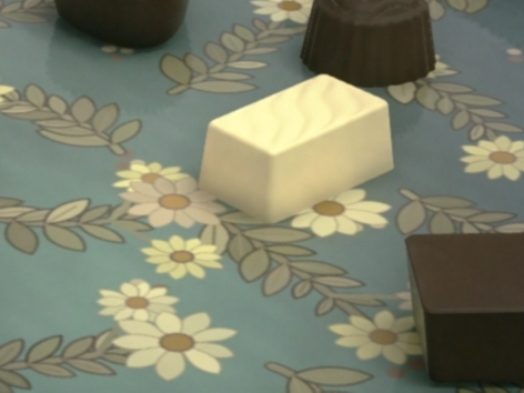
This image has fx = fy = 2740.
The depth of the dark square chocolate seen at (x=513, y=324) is 47 centimeters.
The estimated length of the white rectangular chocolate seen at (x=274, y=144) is 4 centimeters.
